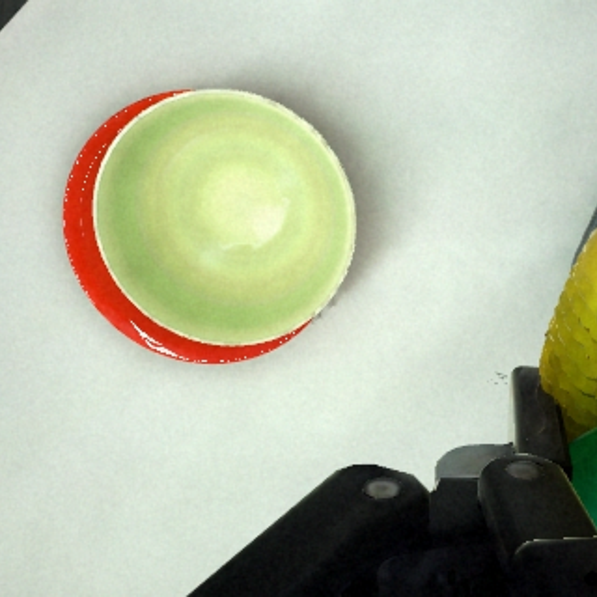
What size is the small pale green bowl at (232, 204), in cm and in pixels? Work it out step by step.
True span ≈ 8.2 cm
Opposite edges: (93, 217), (355, 217)
Span in the image = 355 - 93 = 262 px
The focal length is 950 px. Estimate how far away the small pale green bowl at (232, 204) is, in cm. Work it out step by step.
Distance from the camera = focal length · true span / span in the image = 950 · 8.2 / 262 = 29.7 cm
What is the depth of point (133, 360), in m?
0.353
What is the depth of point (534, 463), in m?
0.126
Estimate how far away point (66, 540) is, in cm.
37.6
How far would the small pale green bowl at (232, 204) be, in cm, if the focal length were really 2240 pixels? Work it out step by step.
Distance from the camera = focal length · true span / span in the image = 2240 · 8.2 / 262 = 70.1 cm
